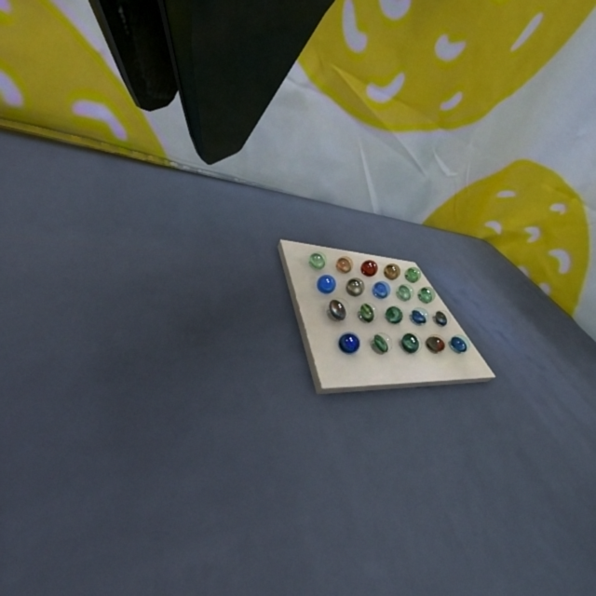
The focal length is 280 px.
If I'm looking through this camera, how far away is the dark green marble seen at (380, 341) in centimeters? 17.1 centimeters.
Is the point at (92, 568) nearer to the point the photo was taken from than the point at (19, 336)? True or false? True.
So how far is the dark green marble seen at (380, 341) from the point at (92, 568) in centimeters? 15.2 centimeters.
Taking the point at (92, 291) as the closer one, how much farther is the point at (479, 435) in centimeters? 2.8 centimeters.
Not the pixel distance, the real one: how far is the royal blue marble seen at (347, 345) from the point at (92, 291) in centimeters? 13.9 centimeters.
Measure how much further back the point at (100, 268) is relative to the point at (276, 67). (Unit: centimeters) 8.5 centimeters.
